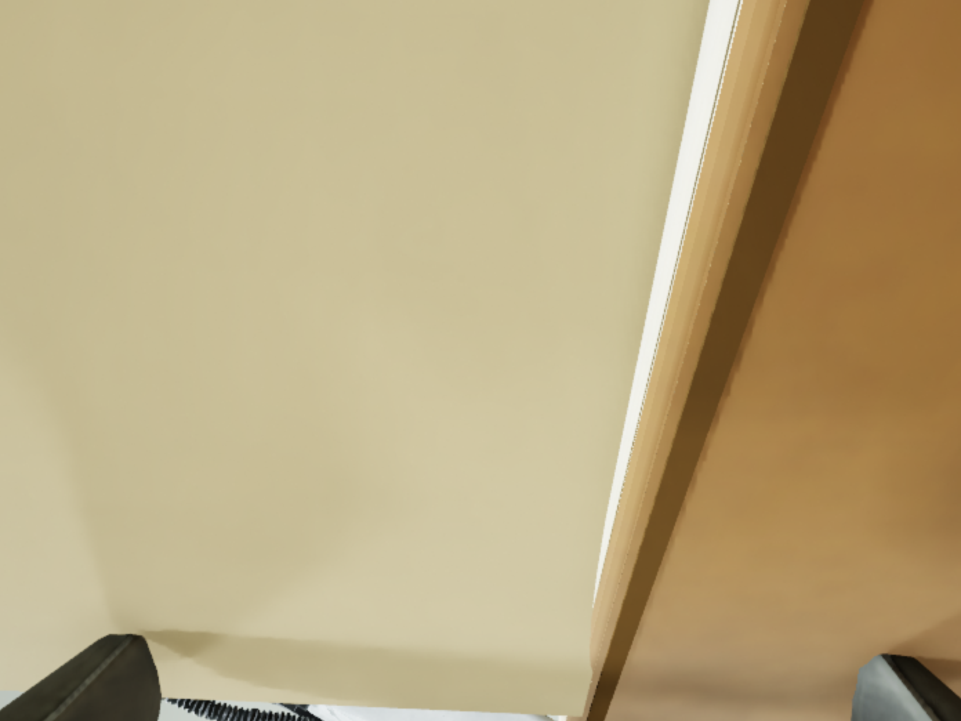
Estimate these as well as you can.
Q1. Sideways and up-down adjustment to point the claw at pixel x=616, y=713?
A1. right by 0.6 inches, down by 0.7 inches

Q2. Please report the left/right offset of pixel x=213, y=712 from the gripper.
A2. left by 6.6 inches

Q3. Determine if the end effector, advanced 20 inches along its pointing direction, would still be short of pixel x=213, y=712. Write 1 for yes and 0 for no.
A3. 0

Q4. Which one, up or down in the camera frame, makes the tool point straight at pixel x=213, y=712?
A4. down

